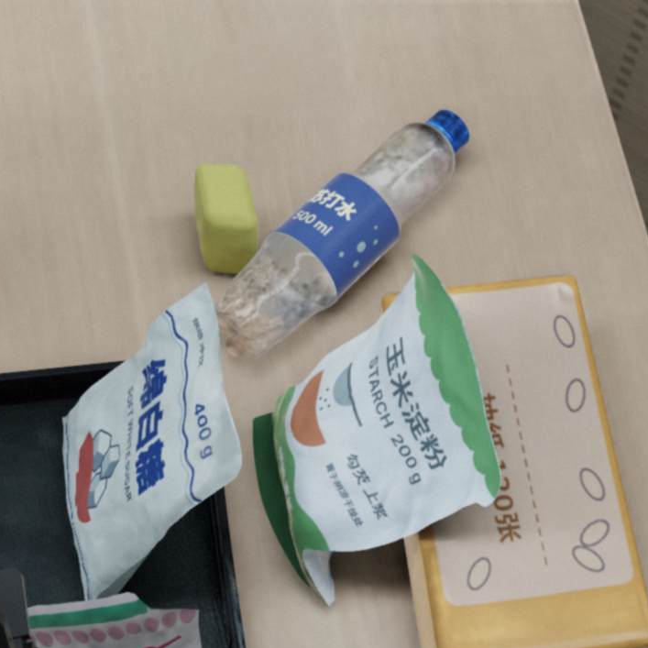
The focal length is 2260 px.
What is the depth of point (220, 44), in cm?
160.4
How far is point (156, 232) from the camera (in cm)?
152.8
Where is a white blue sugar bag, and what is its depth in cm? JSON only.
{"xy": [140, 431], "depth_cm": 132.7}
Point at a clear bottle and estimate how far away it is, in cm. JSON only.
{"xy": [390, 189], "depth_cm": 149.1}
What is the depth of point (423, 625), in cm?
135.9
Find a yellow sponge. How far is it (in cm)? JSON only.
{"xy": [214, 208], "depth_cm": 145.7}
